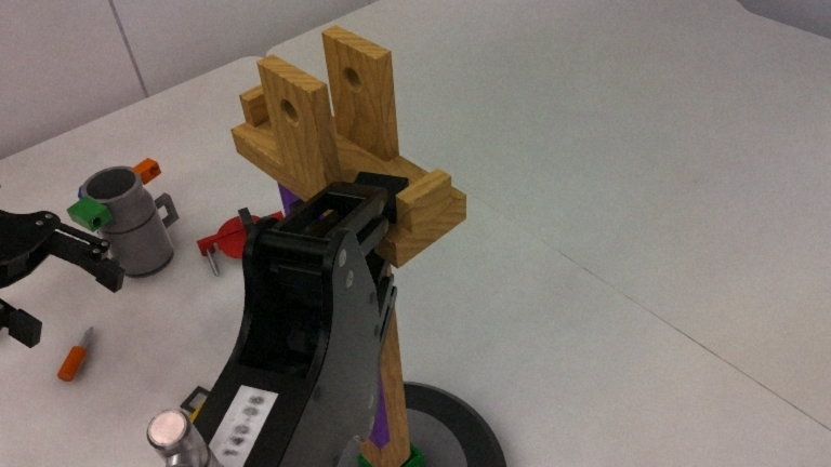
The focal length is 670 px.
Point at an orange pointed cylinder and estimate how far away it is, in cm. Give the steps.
Pixel: (68, 367)
Edges: (63, 380), (92, 326)
Size in the image = √((92 − 63)² + (380 − 326)²) = 61 px
True size ≈ 5.4 cm
Depth = focal length × true size ÷ size in the image = 670 × 5.4 ÷ 61 = 59.3 cm
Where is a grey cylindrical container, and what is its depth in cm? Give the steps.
Pixel: (115, 188)
Edges: (105, 168), (147, 276)
Size in the image = √((147 − 105)² + (276 − 168)²) = 116 px
True size ≈ 11.0 cm
Depth = focal length × true size ÷ size in the image = 670 × 11.0 ÷ 116 = 63.5 cm
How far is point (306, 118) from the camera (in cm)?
22.1
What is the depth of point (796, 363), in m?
0.55
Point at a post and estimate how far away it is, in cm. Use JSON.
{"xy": [324, 150], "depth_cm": 22.7}
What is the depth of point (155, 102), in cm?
88.6
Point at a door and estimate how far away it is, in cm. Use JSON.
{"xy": [229, 241], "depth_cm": 66.0}
